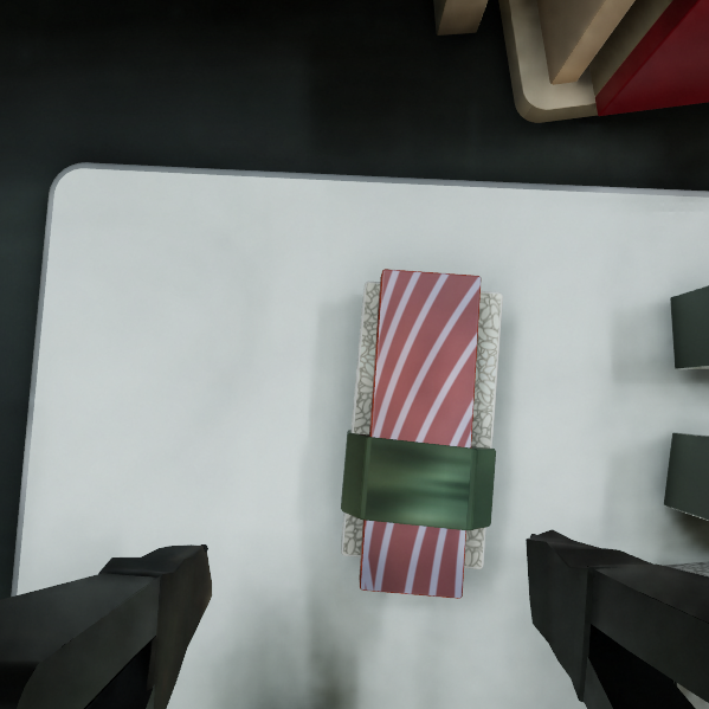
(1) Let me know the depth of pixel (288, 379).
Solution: 21 centimetres from the camera.
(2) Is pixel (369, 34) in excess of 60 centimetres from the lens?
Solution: no
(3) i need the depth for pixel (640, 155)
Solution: Estimated at 22 centimetres.
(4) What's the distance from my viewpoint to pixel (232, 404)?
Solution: It's 21 centimetres away.
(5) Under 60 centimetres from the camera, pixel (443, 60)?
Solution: yes
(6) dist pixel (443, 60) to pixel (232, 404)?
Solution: My estimate is 12 centimetres.
